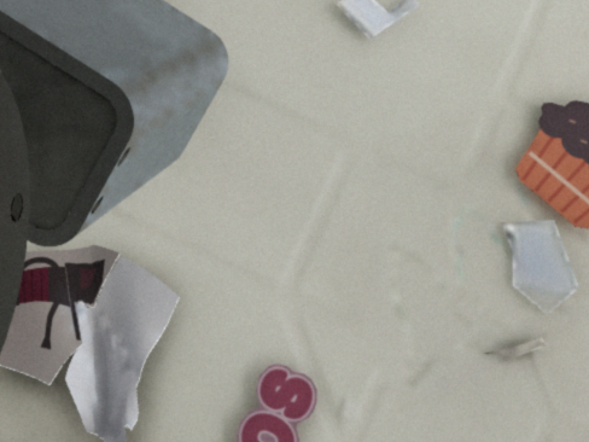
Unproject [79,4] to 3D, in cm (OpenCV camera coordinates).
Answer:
(-5.6, -5.6, 37.2)

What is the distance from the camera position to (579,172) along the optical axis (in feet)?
1.671

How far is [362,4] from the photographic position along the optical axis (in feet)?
1.700

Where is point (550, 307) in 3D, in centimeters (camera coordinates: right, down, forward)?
(9.0, 3.0, 49.7)

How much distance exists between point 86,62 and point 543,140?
0.221 m

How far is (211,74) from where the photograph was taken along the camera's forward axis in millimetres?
398

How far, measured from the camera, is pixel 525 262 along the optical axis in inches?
19.69

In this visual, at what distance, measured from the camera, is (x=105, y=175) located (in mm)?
344

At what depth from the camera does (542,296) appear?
0.498 m

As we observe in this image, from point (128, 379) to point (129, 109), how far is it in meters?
0.152

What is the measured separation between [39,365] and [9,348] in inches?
0.46

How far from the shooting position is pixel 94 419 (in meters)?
0.469

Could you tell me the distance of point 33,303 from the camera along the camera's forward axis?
18.61 inches

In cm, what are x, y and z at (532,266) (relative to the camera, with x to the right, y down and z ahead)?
(8.4, 1.6, 50.0)

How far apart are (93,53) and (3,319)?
0.454 ft

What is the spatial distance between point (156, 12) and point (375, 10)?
138 millimetres

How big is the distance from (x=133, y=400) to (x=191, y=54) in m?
0.132

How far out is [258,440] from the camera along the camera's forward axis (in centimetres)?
47.5
